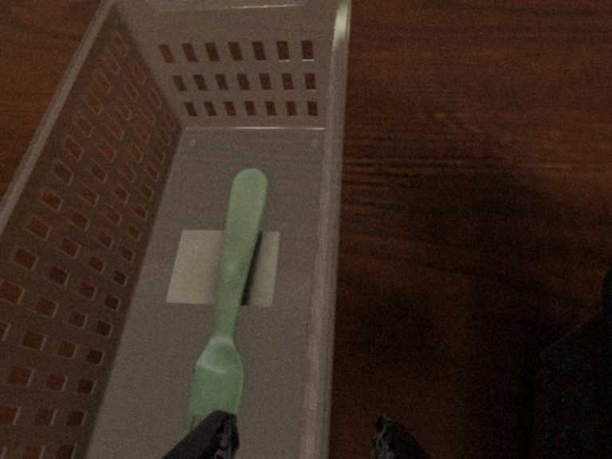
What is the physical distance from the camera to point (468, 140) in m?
0.248

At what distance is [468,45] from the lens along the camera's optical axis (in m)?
0.287

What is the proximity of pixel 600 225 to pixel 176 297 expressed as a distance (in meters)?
0.235

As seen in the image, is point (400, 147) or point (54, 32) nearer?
point (400, 147)

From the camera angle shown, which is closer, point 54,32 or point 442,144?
point 442,144

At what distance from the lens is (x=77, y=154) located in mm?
273

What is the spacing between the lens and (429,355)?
192 millimetres

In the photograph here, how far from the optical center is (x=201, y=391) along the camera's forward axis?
18.6 cm

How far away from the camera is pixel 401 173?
242 millimetres

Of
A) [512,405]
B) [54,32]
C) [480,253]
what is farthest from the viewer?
[54,32]

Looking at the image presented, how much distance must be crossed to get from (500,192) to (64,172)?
0.919 ft

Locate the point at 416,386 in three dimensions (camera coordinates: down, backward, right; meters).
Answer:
(0.074, -0.186, 0.052)

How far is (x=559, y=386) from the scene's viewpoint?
151mm

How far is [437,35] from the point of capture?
0.295 m

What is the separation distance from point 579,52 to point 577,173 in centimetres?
10.5

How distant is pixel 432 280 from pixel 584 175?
114 mm

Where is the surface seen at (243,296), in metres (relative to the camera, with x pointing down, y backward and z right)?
(0.036, -0.210, -0.033)
